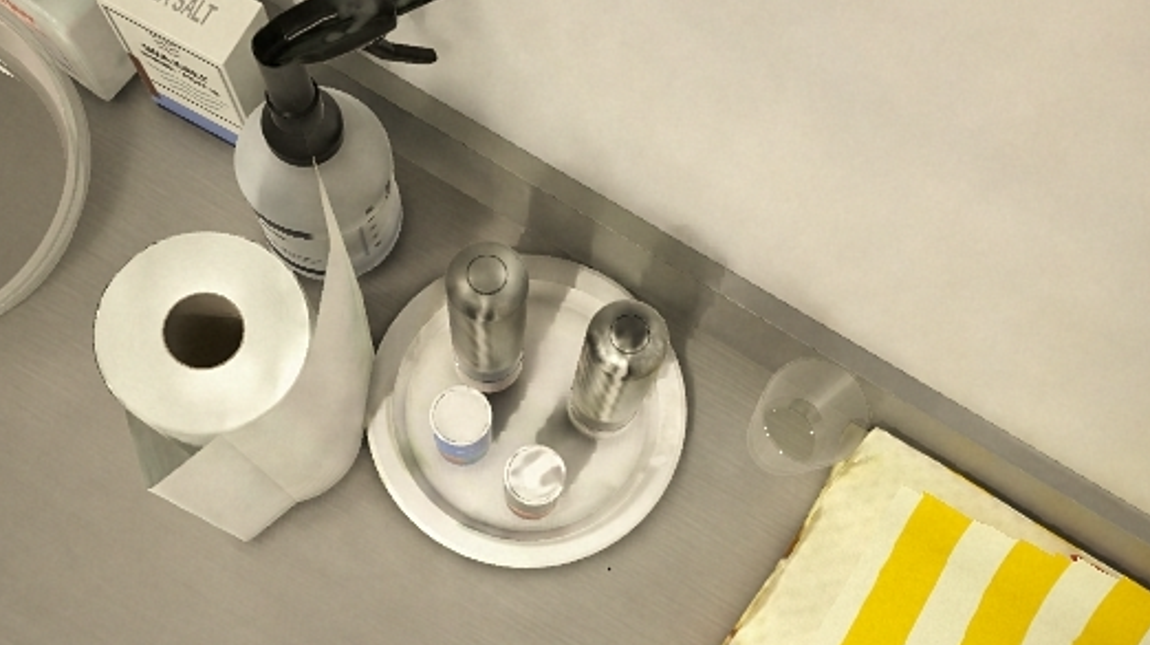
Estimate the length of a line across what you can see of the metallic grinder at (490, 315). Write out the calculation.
Physical size ≈ 4.6 cm
Edges: (449, 315), (526, 315)
Size in pixels = 526 - 449 = 77 px
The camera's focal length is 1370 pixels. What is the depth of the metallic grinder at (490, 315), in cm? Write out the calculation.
Depth = focal length * physical size / size in pixels = 1370 * 4.6 / 77 = 81.8 cm
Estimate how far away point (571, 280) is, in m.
1.012
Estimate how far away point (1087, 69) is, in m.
0.541
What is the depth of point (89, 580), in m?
0.948
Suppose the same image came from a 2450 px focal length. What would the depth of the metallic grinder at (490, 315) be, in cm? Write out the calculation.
Depth = focal length * physical size / size in pixels = 2450 * 4.6 / 77 = 146.4 cm
